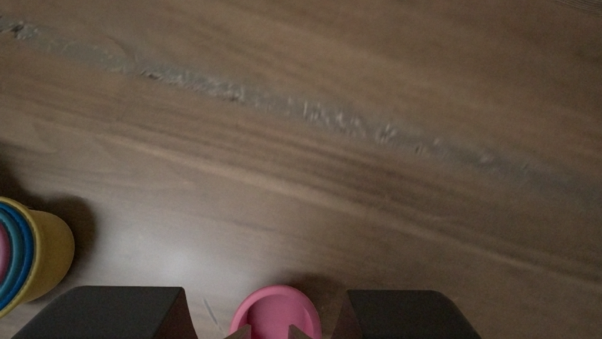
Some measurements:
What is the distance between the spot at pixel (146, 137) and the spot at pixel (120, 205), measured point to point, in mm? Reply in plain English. Somewhere around 65 mm.
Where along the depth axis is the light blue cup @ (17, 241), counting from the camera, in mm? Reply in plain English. It's roughly 163 mm from the lens.
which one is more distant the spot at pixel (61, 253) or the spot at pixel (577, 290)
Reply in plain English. Farther: the spot at pixel (577, 290)
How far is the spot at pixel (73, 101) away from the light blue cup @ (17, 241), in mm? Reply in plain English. I'd say 140 mm.
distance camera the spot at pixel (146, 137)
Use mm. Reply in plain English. That's 240 mm.
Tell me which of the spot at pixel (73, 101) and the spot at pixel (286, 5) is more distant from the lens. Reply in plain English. That would be the spot at pixel (286, 5).
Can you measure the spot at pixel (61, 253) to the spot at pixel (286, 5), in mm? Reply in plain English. Looks like 314 mm.
